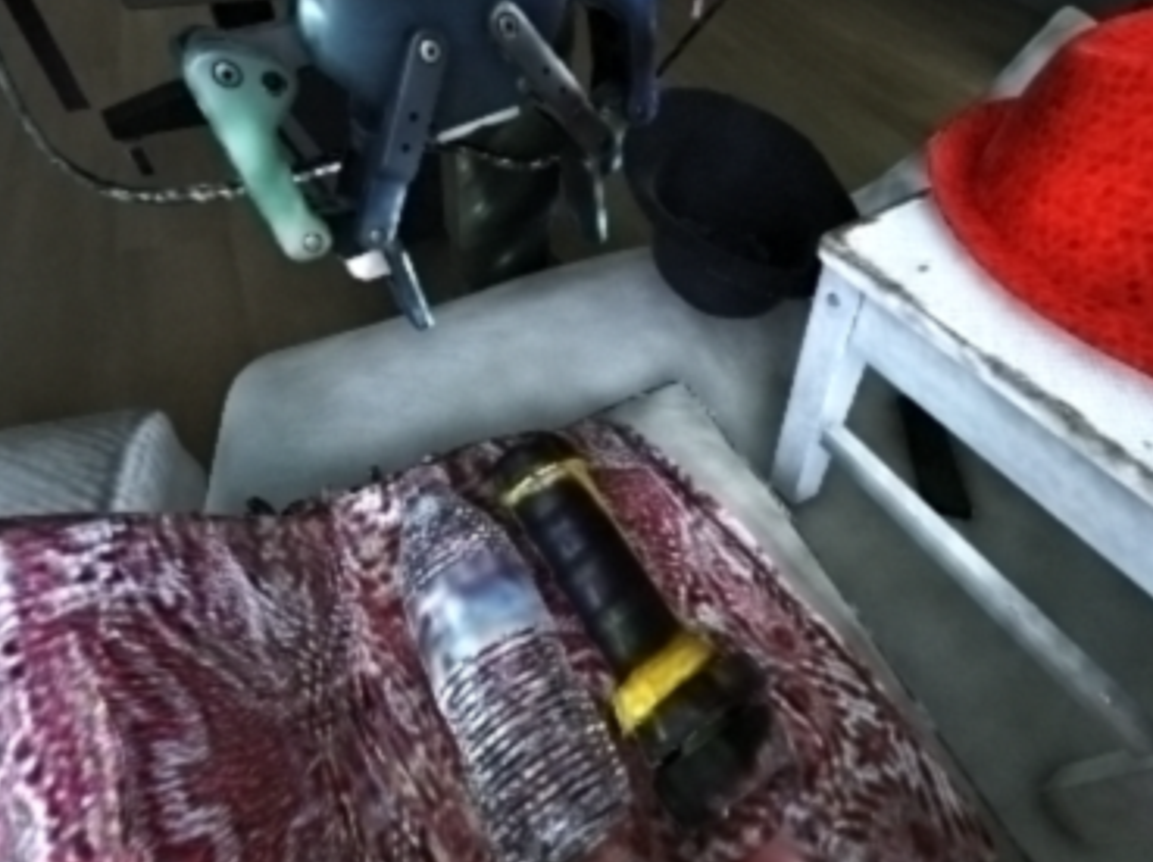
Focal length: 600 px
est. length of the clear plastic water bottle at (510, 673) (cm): 18
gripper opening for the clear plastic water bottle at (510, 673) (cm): 6
